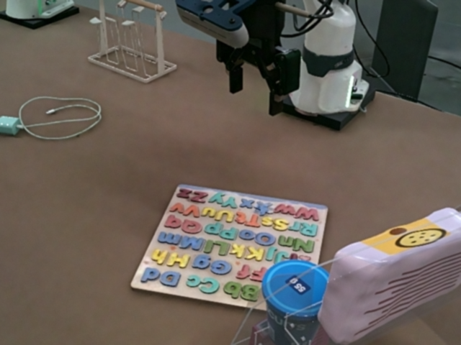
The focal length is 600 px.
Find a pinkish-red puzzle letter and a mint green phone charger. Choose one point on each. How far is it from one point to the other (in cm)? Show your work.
Pinkish-red puzzle letter: pixel (315, 217), depth: about 113.8 cm
Mint green phone charger: pixel (10, 126), depth: about 135.6 cm
Difference in the image plane: about 68.0 cm
Depth difference = 135.6 - 113.8 = 21.8 cm
Distance = sqrt(difference in the image plane^2 + depth difference^2) = sqrt(68.0^2 + 21.8^2) = 71.4 cm
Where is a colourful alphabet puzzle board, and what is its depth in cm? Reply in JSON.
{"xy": [207, 267], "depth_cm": 102.1}
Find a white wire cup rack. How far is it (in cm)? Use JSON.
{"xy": [160, 69], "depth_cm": 164.1}
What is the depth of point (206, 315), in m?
0.95
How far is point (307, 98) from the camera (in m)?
1.43
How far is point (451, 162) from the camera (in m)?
1.34
